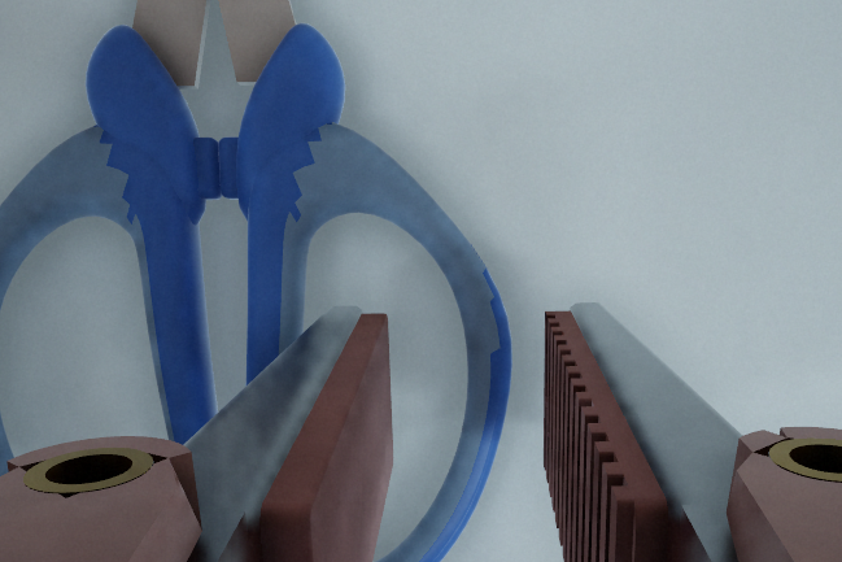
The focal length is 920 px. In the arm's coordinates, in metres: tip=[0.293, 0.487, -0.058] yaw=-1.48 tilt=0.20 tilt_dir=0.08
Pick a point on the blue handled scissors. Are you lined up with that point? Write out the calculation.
Blue handled scissors: pixel (161, 149)
Going straight down, the gripper lands at: (467, 387)
Error right in the picture: about -0.036 m
Error up in the picture: about 0.029 m
Picture right, in the arm's axes = (cos(yaw), sin(yaw)) = (cos(-1.48), sin(-1.48)) = (0.091, -0.996)
Picture up, in the arm's axes = (-sin(yaw), cos(yaw)) = (0.996, 0.091)
Move = error right * picture right + error up * picture up = -0.036 * (0.091, -0.996) + 0.029 * (0.996, 0.091) = (0.026, 0.038) m
Target = tip + move = (0.293, 0.487) + (0.026, 0.038) = (0.319, 0.525) m
Length of the move = sqrt(0.026^2 + 0.038^2) = 0.046 m
Lined up (within 0.02 m)? 0.046 >= 0.02, so no
